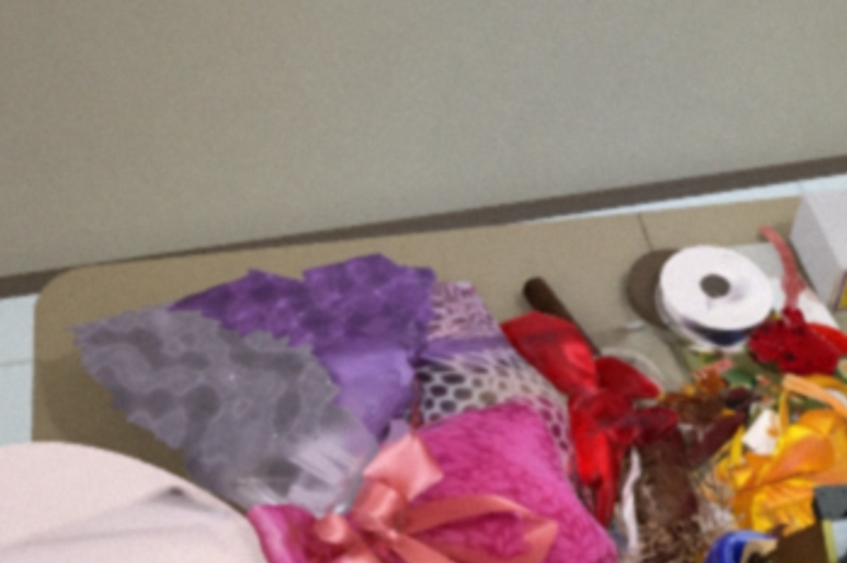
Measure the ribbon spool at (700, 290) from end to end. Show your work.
Actual span: about 11.5 cm
Edge pixels: (662, 271), (764, 322)
Apparent span = sqrt((764 - 662)^2 + (322 - 271)^2) = 114 px
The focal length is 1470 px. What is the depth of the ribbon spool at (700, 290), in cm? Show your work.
Distance from the camera = focal length * actual span / apparent span = 1470 * 11.5 / 114 = 148.3 cm
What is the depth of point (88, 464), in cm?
122.0
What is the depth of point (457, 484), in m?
1.227
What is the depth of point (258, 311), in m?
1.346
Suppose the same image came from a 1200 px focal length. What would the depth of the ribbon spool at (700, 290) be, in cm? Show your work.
Distance from the camera = focal length * actual span / apparent span = 1200 * 11.5 / 114 = 121.1 cm
